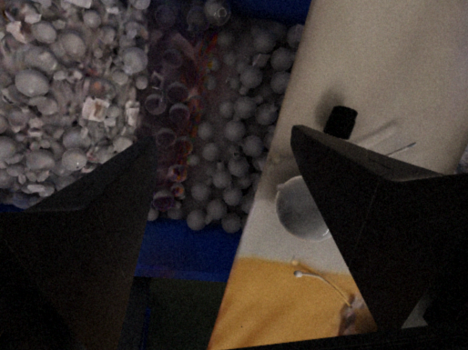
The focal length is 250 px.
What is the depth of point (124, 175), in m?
0.07
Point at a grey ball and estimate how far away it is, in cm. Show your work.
Location: (218, 9)
Opposite edges: (203, 10), (230, 10)
Size in pixels = 230 - 203 = 27 px
Physical size ≈ 3.7 cm
Depth = focal length · physical size / size in pixels = 250 · 3.7 / 27 = 34.3 cm
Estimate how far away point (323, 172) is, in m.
0.09
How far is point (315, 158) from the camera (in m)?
0.09
